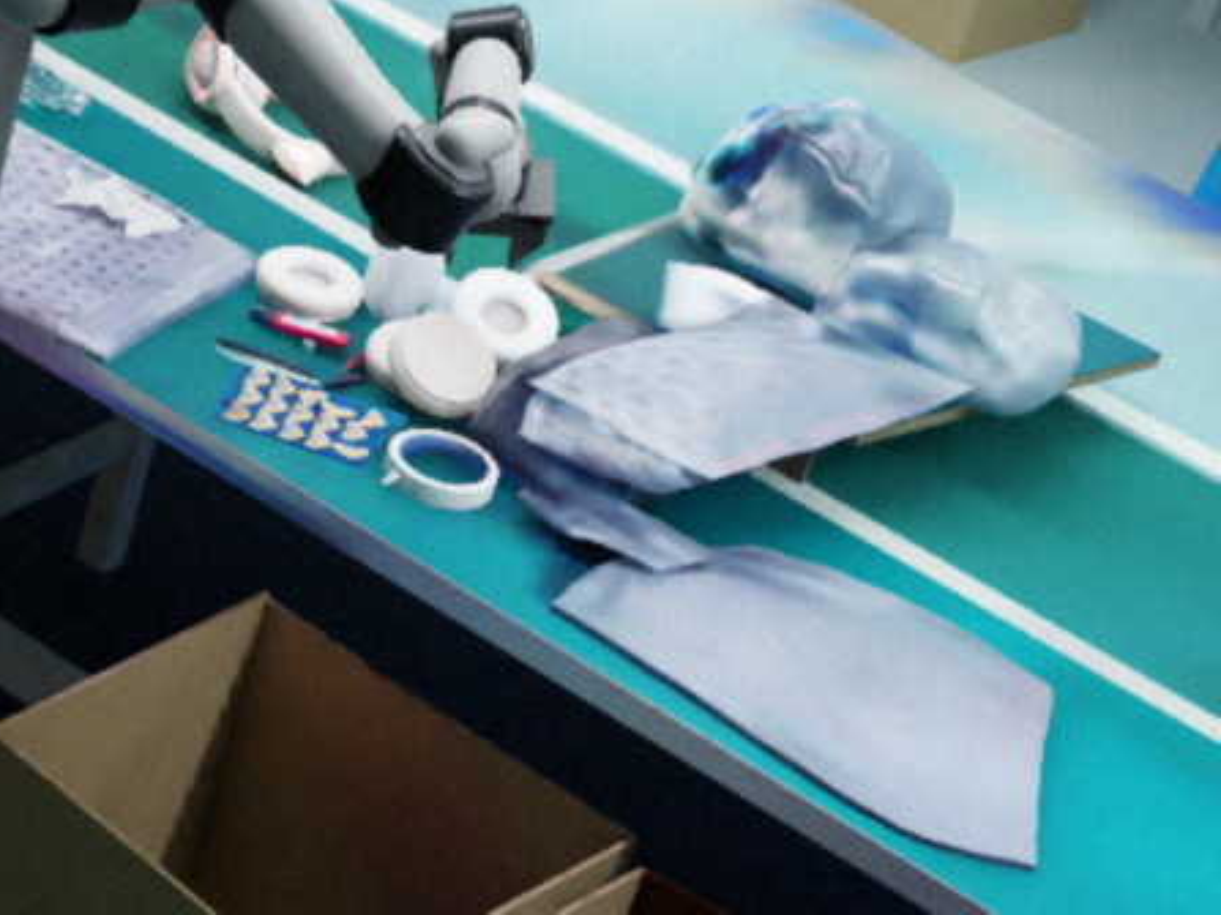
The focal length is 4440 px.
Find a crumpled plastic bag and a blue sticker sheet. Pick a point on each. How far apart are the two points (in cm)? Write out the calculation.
Crumpled plastic bag: at (763, 187), depth ≈ 391.5 cm
Blue sticker sheet: at (370, 427), depth ≈ 368.1 cm
Difference across the image ≈ 40.7 cm
Depth difference = 391.5 - 368.1 = 23.4 cm
Total distance = √(difference across the image² + depth difference²) = √(40.7² + 23.4²) = 46.9 cm
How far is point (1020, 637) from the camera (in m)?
3.66
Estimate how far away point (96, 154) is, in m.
3.98
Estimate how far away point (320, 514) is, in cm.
356.4
